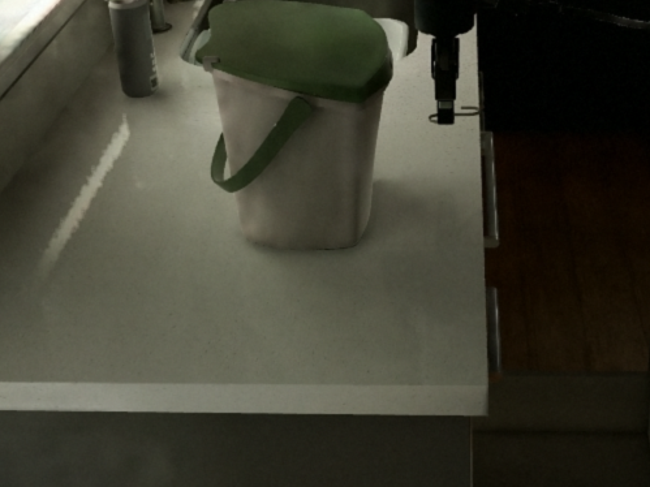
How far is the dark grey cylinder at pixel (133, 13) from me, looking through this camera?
Somewhere near 1.73 m.

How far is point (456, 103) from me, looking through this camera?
Somewhere near 1.71 m.

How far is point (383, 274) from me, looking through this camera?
Somewhere near 1.32 m.

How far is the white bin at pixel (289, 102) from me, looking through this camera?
Somewhere near 1.23 m.

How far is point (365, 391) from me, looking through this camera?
Somewhere near 1.15 m.

